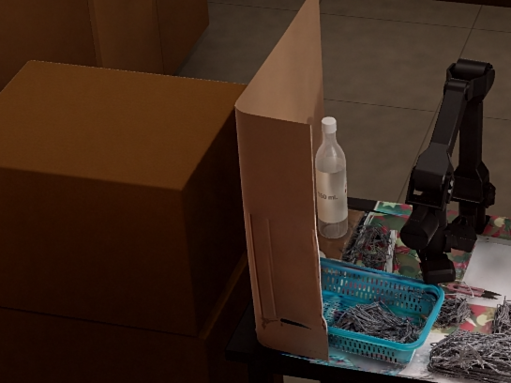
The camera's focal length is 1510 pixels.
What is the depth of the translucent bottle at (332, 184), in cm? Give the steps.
Real size ≈ 6.3 cm
Edge pixels: (316, 185), (346, 184)
Size in the image = √((346 - 316)² + (185 - 184)²) = 30 px
Distance = focal length × real size / size in the image = 1510 × 6.3 / 30 = 317.1 cm
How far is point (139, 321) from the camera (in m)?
2.988
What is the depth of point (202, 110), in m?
2.990
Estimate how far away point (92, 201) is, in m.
2.835
